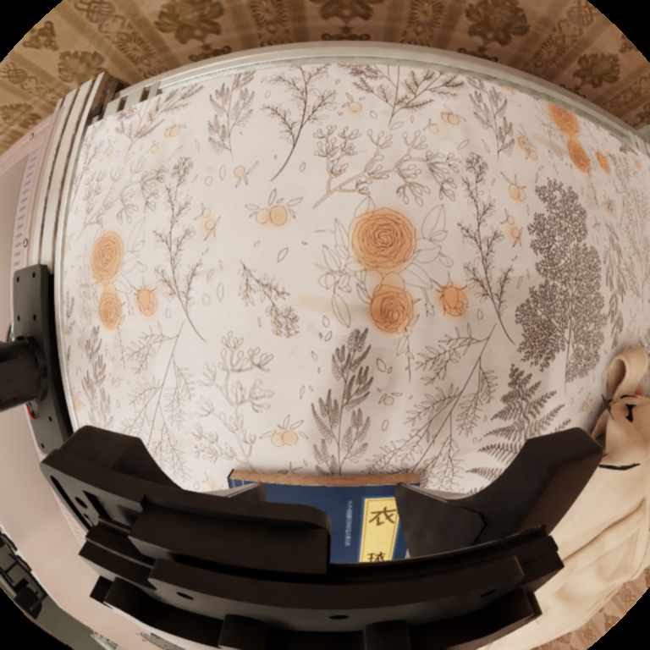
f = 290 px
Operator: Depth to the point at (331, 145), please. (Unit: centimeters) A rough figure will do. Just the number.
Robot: 16
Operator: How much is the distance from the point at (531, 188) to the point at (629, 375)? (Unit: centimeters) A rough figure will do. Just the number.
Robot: 17
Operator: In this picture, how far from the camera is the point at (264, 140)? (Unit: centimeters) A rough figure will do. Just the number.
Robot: 16
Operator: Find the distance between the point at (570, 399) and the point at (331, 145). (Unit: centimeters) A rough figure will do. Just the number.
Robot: 26
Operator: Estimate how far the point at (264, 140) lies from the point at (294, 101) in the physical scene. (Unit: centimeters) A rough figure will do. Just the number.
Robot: 4
